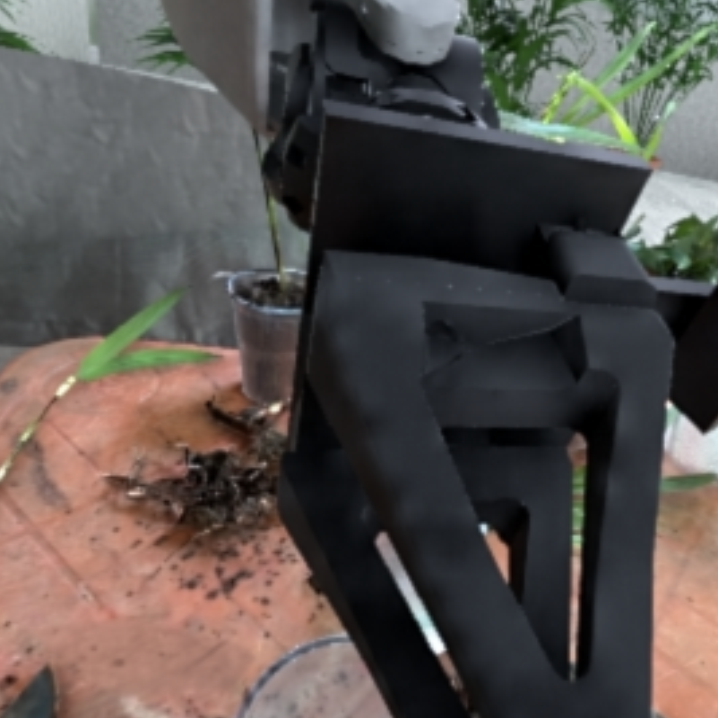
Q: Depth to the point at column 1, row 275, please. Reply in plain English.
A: Estimated at 68.1 cm.
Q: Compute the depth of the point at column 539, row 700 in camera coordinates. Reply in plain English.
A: Roughly 7.7 cm.
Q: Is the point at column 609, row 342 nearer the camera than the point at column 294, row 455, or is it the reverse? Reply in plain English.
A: The point at column 609, row 342 is closer.
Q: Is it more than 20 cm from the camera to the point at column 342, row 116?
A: no
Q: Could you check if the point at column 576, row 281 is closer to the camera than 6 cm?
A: no
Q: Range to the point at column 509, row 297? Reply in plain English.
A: It's about 10.6 cm away.
